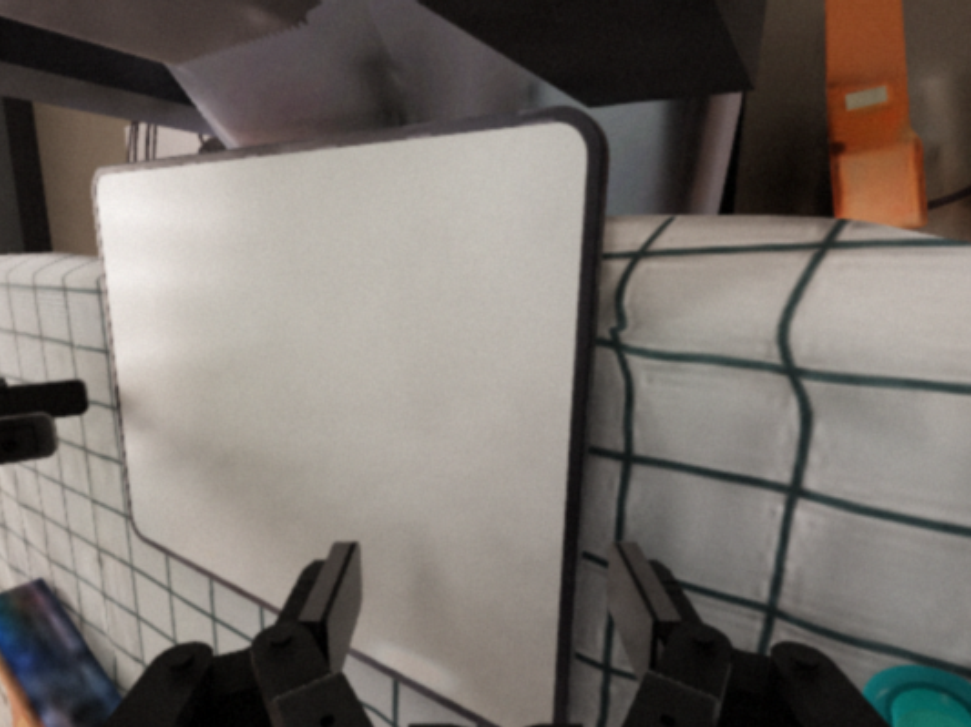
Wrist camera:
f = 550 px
Q1. The white dry erase board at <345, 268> — how much sideways and how much up or down to line up (m)? Positive means right and up.
A1. [-0.054, 0.084]

Q2. The surface at <592, 718> — how much sideways and how much up or down to line up (m)? Use signs: + is right and up.
A2. [0.040, -0.072]

Q3. The surface at <532, 155> — how much sideways and how much up or down to line up (m)? Positive means right and up.
A3. [0.015, 0.120]

Q4. Along the gripper's forward direction, how far do the fingertips have left to the white dry erase board (m)?
A4. 0.074

Q5. Which side of the fingers is the surface at <357, 507> on, and how far over (m)? Use signs: + is right.
A5. -0.052

Q6. How much more forward travel do the fingers need to be level with the surface at <532, 155> (m)?
A6. 0.031

